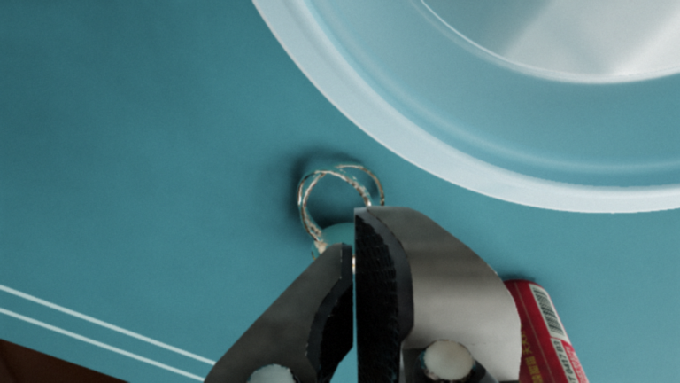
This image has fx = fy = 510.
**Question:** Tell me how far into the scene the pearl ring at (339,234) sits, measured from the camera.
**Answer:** 19 centimetres

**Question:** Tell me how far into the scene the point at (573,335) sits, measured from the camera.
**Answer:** 24 centimetres

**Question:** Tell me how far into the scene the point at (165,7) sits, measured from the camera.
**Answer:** 15 centimetres

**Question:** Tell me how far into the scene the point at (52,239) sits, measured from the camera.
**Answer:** 21 centimetres

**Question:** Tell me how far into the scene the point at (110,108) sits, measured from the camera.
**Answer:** 17 centimetres

